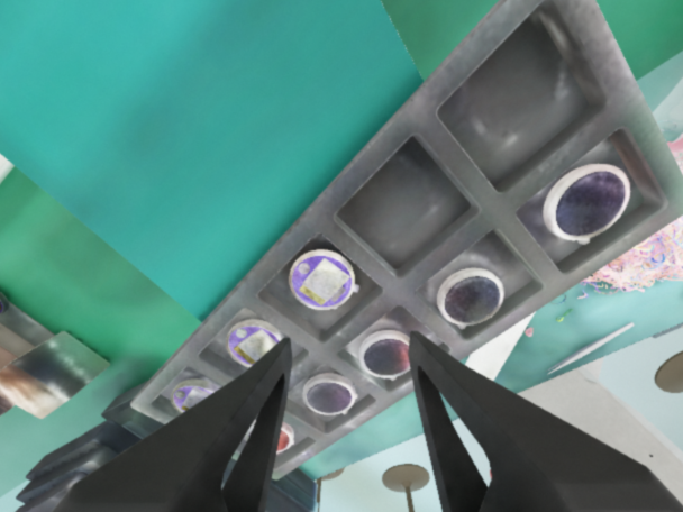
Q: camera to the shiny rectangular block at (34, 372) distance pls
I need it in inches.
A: The shiny rectangular block at (34, 372) lies at roughly 13.6 inches from the camera.
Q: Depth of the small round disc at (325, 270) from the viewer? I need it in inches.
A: Measured from the camera, the small round disc at (325, 270) is 6.8 inches away.
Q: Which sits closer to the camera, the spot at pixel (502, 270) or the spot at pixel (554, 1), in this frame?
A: Between the spot at pixel (502, 270) and the spot at pixel (554, 1), the one that comes first in depth is the spot at pixel (554, 1).
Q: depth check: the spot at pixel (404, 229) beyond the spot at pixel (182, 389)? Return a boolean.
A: False
